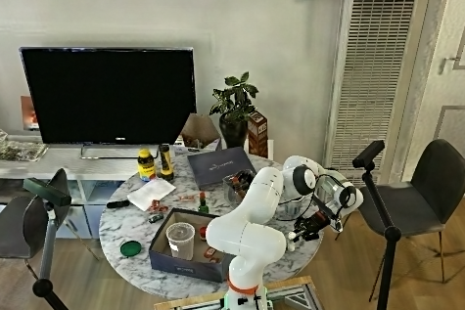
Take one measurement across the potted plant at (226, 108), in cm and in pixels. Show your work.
True span ≈ 23.1 cm
Opposite edges: (212, 106), (253, 112)
Span in the image = √((253 − 212)² + (112 − 106)²) = 41 px
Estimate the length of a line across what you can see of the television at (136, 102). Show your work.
True span ≈ 94.9 cm
Opposite edges: (32, 102), (196, 102)
Span in the image = 196 − 32 = 164 px
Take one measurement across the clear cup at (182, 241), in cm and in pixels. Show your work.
True span ≈ 9.8 cm
Opposite edges: (169, 241), (193, 241)
Span in the image = 193 − 169 = 24 px
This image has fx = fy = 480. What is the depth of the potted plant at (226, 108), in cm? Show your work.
Distance from the camera = focal length × true span / span in the image = 480 × 23.1 / 41 = 270.4 cm
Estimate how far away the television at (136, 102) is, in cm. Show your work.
Distance from the camera = focal length × true span / span in the image = 480 × 94.9 / 164 = 277.8 cm
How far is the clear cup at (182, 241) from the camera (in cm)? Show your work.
Distance from the camera = focal length × true span / span in the image = 480 × 9.8 / 24 = 196.0 cm
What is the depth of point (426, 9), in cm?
269.7
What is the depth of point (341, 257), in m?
3.080
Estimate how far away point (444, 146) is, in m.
2.641
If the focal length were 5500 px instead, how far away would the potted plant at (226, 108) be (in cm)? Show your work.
Distance from the camera = focal length × true span / span in the image = 5500 × 23.1 / 41 = 3098.8 cm
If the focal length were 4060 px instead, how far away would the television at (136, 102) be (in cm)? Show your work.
Distance from the camera = focal length × true span / span in the image = 4060 × 94.9 / 164 = 2349.4 cm
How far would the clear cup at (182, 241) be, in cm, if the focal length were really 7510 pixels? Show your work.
Distance from the camera = focal length × true span / span in the image = 7510 × 9.8 / 24 = 3066.6 cm
